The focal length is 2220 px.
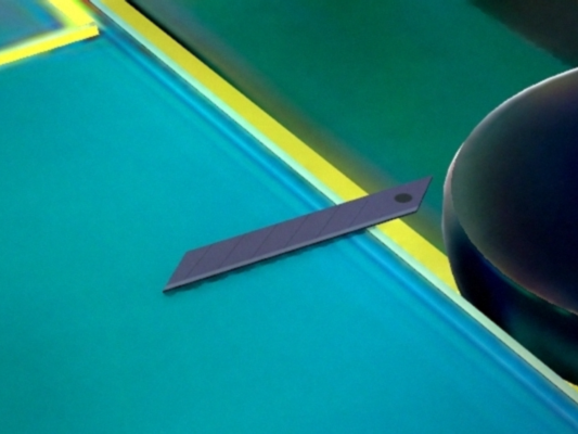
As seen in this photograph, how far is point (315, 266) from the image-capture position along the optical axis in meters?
0.54

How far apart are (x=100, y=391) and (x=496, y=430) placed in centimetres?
9.1

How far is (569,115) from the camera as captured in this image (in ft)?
3.72

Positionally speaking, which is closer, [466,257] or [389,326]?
[389,326]

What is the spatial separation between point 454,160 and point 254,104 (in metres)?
0.95

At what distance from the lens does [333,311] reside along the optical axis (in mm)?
526

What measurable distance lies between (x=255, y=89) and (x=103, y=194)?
1509 mm

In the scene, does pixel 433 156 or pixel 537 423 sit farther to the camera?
pixel 433 156

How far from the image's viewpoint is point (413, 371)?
50.3cm

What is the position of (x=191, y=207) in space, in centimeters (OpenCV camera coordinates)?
(-2.5, -0.2, 57.0)

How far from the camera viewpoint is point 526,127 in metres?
1.13

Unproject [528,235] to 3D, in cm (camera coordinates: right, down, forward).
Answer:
(11.3, 0.9, 104.4)

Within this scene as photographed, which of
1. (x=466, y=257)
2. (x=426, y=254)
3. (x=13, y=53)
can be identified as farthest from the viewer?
(x=426, y=254)

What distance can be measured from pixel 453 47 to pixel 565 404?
5.433 feet

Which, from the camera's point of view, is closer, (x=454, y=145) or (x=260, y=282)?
(x=260, y=282)

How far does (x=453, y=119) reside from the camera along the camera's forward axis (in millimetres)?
2011

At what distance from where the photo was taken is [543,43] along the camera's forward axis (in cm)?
212.4

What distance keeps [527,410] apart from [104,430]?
9.4 centimetres

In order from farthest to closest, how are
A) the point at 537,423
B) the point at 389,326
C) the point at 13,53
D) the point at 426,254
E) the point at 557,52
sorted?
the point at 557,52 → the point at 426,254 → the point at 13,53 → the point at 389,326 → the point at 537,423

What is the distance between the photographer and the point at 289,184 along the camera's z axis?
1.891 feet

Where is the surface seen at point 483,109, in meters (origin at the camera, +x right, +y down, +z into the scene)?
(0.177, -0.099, 2.024)

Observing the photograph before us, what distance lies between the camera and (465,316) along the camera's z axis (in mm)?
521
